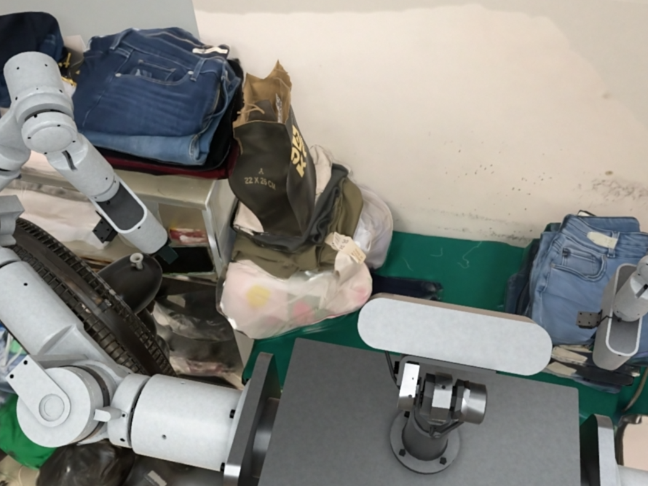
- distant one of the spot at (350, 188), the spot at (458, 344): The spot at (350, 188)
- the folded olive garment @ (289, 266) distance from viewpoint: 1288 mm
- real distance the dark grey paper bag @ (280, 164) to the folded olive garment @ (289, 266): 219 mm
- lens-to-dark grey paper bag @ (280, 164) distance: 1198 mm
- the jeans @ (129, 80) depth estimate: 1140 mm
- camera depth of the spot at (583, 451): 672 mm
